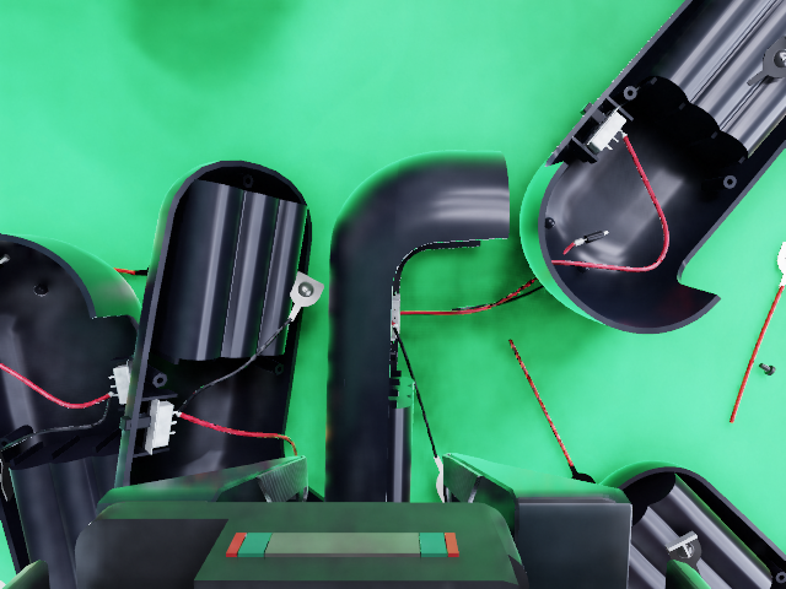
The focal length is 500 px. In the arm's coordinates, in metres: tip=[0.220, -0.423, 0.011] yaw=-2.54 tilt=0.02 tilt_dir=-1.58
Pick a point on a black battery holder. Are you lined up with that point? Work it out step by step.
Black battery holder: at (703, 138)
Going straight down, the gripper lands at: (378, 451)
Error right in the picture ≈ 0.109 m
Error up in the picture ≈ 0.112 m
Picture right, in the arm's axes = (cos(yaw), sin(yaw)) = (cos(-2.54), sin(-2.54)) = (-0.824, -0.566)
Picture up, in the arm's axes = (-sin(yaw), cos(yaw)) = (0.566, -0.824)
Move = error right × picture right + error up × picture up = 0.109 × (-0.824, -0.566) + 0.112 × (0.566, -0.824) = (-0.026, -0.154) m
Target = tip + move = (0.220, -0.423) + (-0.026, -0.154) = (0.194, -0.577) m
Length of the move = √((-0.026)² + (-0.154)²) = 0.156 m
Lined up (within 0.02 m)? 0.156 ≥ 0.02, so no
